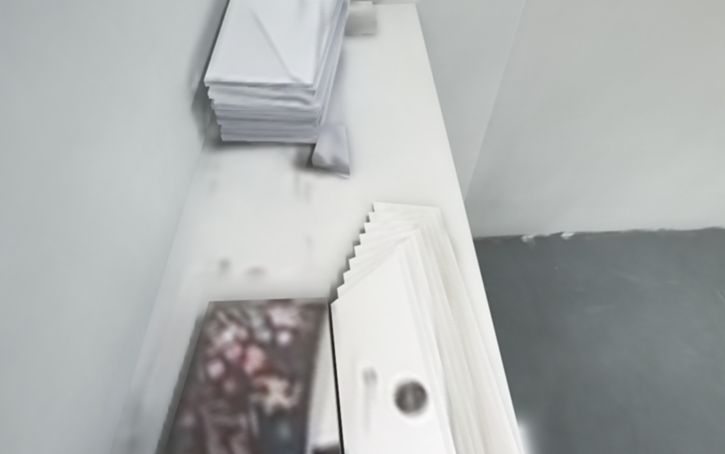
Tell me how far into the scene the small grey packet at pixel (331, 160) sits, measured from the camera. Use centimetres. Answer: 40.8
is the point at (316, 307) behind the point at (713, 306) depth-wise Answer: No.
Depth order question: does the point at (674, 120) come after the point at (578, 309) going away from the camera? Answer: No.
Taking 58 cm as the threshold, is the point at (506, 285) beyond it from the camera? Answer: Yes.
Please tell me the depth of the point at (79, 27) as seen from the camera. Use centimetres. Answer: 25.0
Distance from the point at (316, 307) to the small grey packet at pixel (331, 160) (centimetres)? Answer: 16.4
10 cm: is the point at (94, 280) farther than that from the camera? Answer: Yes.
